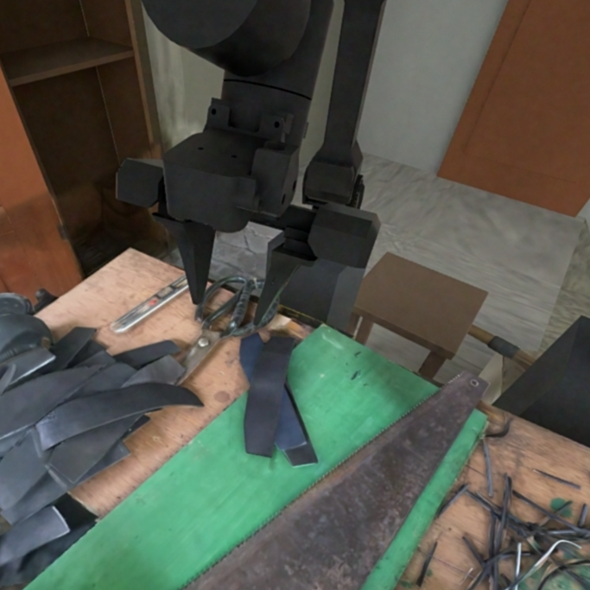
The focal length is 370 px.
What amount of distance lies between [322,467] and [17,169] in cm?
129.6

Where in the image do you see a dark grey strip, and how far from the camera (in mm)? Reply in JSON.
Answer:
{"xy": [68, 422], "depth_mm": 309}

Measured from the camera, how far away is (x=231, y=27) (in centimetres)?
15.3

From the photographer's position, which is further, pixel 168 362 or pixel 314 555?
pixel 168 362

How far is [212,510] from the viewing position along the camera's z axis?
31.8 centimetres

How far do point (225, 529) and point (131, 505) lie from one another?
92 mm

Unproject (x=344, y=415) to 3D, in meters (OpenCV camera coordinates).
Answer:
(0.053, 0.139, 0.415)

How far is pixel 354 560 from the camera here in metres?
0.304

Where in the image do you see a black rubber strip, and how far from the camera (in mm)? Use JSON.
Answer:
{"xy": [273, 358], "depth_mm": 452}

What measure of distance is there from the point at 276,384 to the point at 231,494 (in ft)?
0.433

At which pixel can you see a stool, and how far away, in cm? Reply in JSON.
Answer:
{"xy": [386, 298], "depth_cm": 112.8}

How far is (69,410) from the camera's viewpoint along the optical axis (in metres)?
0.317

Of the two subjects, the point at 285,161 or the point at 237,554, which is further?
the point at 237,554

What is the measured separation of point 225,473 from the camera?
346 mm

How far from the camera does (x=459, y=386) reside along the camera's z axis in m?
0.464

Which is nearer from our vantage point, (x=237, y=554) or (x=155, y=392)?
(x=237, y=554)

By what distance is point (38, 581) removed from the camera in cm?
25.3

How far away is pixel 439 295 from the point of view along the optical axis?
1160 mm

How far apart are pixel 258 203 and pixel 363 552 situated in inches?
12.09

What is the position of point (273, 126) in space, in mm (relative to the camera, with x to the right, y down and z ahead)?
(-15, -94, 227)
